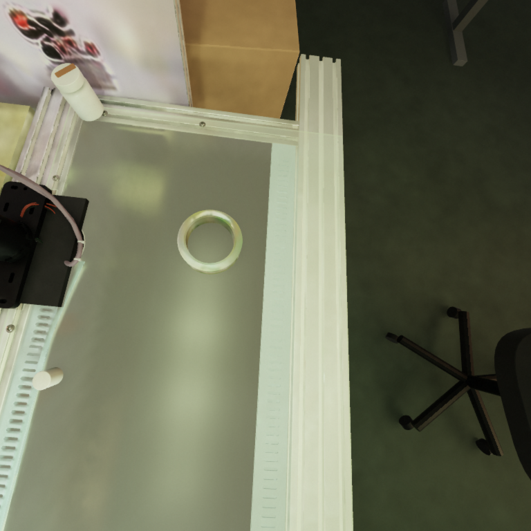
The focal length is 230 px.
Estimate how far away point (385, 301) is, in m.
1.20
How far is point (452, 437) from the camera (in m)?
1.08
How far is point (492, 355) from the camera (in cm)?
117.2
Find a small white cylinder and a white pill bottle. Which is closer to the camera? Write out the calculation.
Small white cylinder: pixel (48, 377), depth ≈ 31.5 cm
White pill bottle: pixel (85, 110), depth ≈ 41.2 cm
Comparison: 31.5 < 41.2
Closer: small white cylinder
